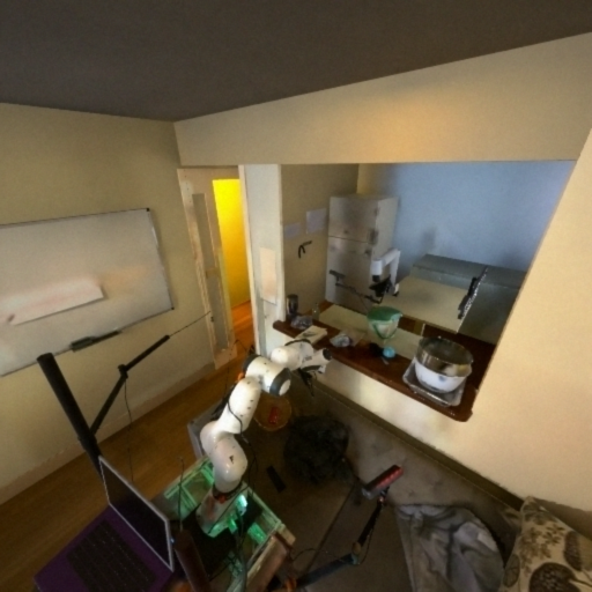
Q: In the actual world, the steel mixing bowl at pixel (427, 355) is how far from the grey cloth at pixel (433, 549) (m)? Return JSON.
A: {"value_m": 0.89}
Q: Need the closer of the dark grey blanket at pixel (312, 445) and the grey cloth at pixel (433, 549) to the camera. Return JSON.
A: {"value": "grey cloth"}
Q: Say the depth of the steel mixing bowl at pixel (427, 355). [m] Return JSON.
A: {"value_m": 1.27}
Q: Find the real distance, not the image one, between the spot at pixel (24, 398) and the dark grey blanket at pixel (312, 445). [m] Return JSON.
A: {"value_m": 2.00}
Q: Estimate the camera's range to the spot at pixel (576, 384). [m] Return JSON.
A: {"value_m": 0.96}
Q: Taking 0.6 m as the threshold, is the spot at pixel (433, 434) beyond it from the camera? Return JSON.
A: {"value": true}
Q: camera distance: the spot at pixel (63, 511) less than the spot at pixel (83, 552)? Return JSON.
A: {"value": false}
